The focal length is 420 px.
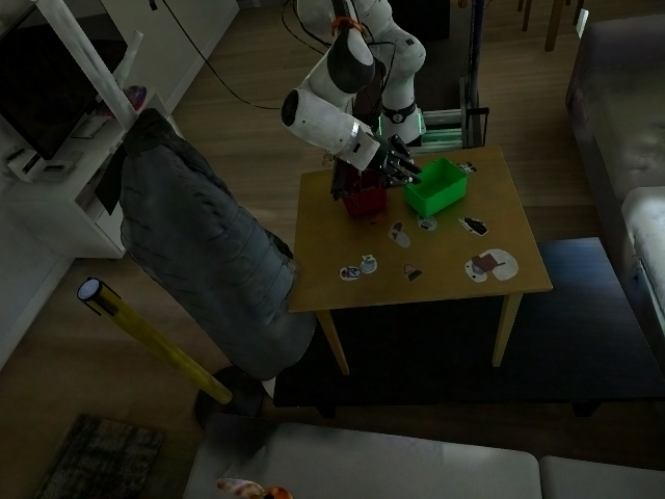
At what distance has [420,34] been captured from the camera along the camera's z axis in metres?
2.058

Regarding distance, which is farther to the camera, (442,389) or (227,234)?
(442,389)

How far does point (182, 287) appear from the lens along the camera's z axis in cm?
96.9

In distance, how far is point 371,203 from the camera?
1126 mm

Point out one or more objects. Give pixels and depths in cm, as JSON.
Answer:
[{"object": "white coat rack", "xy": [57, 19], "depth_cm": 66.8}, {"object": "yellow barrier post", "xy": [232, 399], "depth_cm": 182.8}, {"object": "orange plush octopus", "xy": [239, 484], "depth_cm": 113.8}]

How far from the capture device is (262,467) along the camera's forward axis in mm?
1292

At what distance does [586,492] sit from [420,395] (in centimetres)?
48.2

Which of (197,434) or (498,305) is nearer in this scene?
(498,305)

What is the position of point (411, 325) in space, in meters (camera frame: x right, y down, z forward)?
(0.285, 0.274, 1.505)

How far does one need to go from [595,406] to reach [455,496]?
0.698 meters

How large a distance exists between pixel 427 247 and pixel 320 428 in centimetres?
70.7

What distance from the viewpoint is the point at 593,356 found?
1324 millimetres

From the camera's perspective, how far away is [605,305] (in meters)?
1.418

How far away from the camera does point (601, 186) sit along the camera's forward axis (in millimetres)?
2046

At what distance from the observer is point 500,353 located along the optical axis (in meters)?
1.281

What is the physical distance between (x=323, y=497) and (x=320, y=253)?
0.716 meters

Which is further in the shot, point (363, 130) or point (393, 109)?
point (393, 109)

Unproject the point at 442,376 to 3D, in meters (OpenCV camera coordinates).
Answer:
(0.358, 0.416, 1.372)
